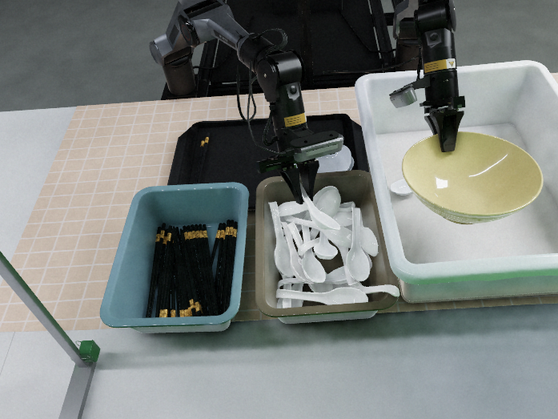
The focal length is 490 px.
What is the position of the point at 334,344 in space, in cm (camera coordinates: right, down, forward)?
(9.1, 22.2, 80.6)

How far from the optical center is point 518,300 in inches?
32.47

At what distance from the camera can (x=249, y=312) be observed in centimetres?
85.8

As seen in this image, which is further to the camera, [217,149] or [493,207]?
[217,149]

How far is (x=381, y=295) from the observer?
79.9 centimetres

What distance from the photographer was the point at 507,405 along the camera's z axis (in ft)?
2.354

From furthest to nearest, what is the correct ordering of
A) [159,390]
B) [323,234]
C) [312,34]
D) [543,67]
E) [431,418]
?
[312,34] > [543,67] > [323,234] > [159,390] > [431,418]

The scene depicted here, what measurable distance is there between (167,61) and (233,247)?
549 millimetres

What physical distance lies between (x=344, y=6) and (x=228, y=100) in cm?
63.2

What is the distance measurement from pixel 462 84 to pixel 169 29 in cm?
66.0

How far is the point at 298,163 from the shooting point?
877 mm

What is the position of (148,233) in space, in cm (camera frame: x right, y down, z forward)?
(-25.3, 4.6, 94.9)

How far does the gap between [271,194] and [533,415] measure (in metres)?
0.561

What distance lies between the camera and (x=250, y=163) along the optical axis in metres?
1.102

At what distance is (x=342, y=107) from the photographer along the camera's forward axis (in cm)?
120.9

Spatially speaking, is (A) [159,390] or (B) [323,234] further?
(B) [323,234]

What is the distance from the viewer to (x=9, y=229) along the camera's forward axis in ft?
3.427
